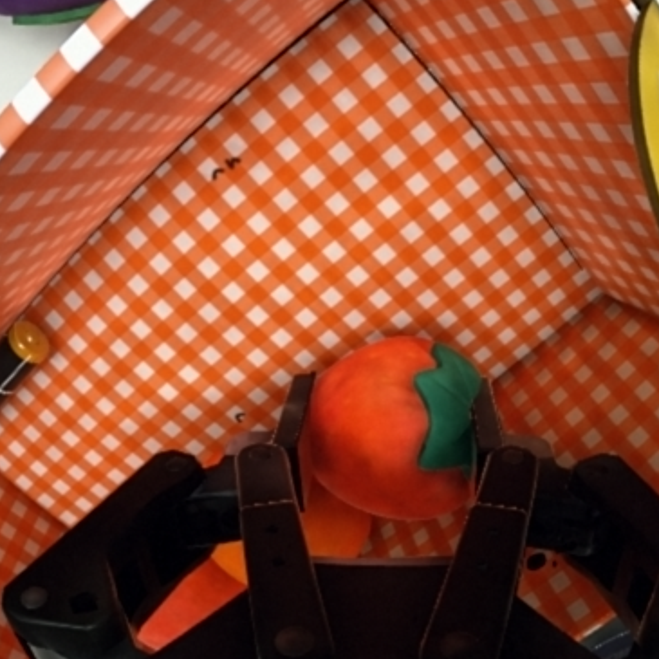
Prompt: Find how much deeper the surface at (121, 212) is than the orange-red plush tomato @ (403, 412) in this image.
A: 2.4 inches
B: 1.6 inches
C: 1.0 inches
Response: C

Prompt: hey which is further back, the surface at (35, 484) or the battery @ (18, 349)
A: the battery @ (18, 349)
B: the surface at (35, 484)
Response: B

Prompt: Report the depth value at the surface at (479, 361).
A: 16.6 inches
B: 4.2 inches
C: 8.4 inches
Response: C

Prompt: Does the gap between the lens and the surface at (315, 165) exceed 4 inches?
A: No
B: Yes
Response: B

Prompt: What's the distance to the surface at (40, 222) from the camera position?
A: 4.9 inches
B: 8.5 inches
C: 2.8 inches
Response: A

